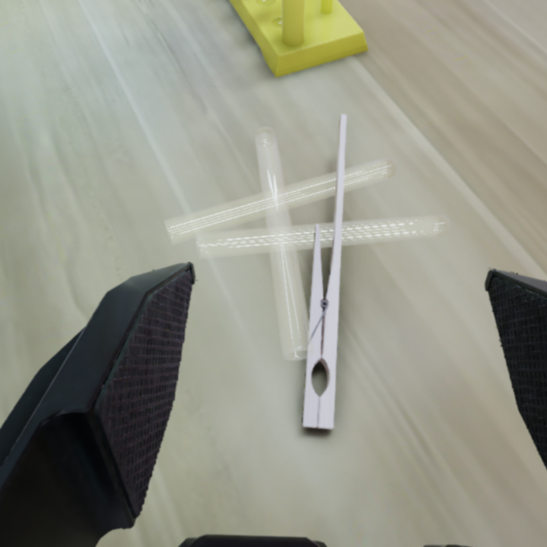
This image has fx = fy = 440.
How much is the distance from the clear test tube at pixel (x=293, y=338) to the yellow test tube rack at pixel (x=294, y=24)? 23 centimetres
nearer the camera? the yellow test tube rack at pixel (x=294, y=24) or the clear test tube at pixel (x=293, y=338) the clear test tube
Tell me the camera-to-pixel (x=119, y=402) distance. 6 centimetres
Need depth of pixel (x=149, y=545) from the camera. 20 centimetres
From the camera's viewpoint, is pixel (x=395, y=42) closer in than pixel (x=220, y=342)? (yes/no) no
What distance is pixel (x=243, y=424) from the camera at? 22 centimetres
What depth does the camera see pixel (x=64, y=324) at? 25 centimetres
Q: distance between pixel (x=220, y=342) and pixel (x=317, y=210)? 10 centimetres
